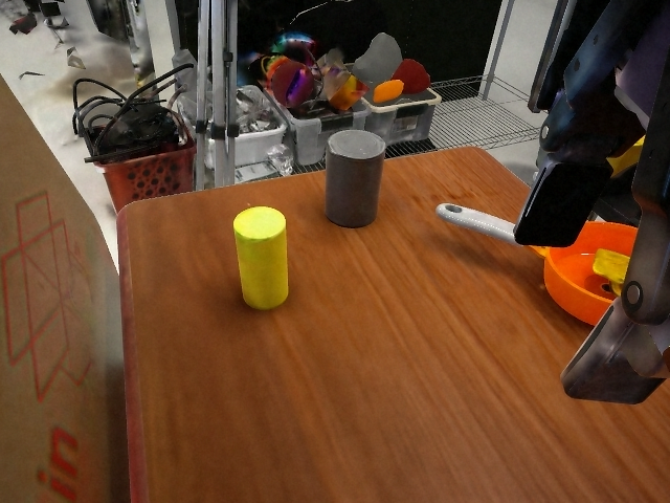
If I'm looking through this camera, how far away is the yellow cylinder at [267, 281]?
10.8 inches.

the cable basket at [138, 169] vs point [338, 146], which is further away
The cable basket at [138, 169].

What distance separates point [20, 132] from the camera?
12.1 inches.

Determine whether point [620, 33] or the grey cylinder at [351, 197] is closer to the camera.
Point [620, 33].

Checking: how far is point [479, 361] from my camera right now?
10.7 inches.

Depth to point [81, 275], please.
12.8 inches.

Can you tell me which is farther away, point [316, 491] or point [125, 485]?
Point [125, 485].

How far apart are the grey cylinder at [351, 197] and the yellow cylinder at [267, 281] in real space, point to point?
3.9 inches.

